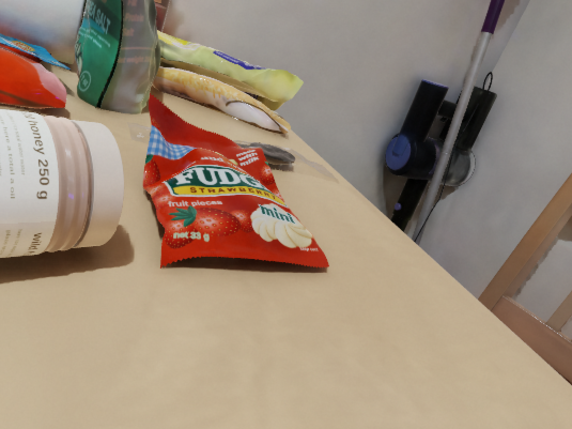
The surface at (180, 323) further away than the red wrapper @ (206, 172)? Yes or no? no
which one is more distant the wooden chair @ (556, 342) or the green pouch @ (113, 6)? the wooden chair
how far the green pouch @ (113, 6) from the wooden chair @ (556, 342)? 86.2 centimeters
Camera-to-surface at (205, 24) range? 80.3 centimeters
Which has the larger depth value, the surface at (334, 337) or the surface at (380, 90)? the surface at (380, 90)
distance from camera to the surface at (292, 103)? 95.2 centimeters
